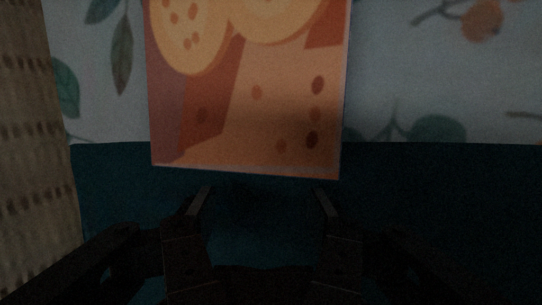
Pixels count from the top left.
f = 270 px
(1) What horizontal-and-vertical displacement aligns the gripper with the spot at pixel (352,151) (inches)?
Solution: 2.2 inches to the right, 1.0 inches up
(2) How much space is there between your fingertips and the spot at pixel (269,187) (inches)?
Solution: 1.1 inches
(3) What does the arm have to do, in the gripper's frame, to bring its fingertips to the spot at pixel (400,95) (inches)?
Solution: 3.1 inches to the right, 2.3 inches up, 0.5 inches forward
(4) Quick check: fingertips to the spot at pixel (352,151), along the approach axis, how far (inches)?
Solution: 0.7 inches
